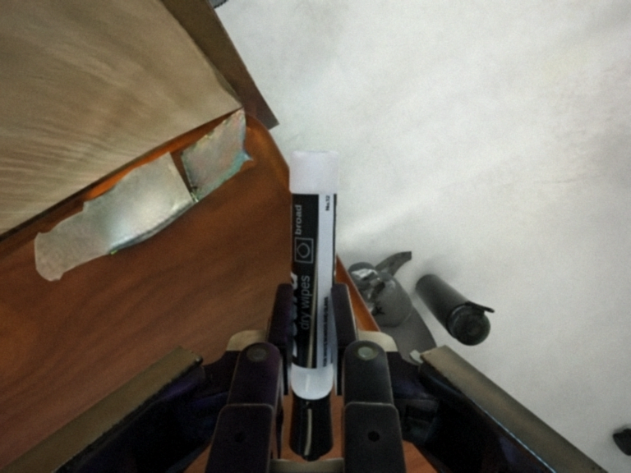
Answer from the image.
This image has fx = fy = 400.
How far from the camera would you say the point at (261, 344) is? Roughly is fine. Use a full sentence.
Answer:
The point at (261, 344) appears at a camera distance of 4 inches.
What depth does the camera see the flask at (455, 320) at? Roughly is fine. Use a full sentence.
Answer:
The depth of the flask at (455, 320) is 29 inches.
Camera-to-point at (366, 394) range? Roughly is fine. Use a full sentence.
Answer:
From the lens, the point at (366, 394) is about 4 inches away.
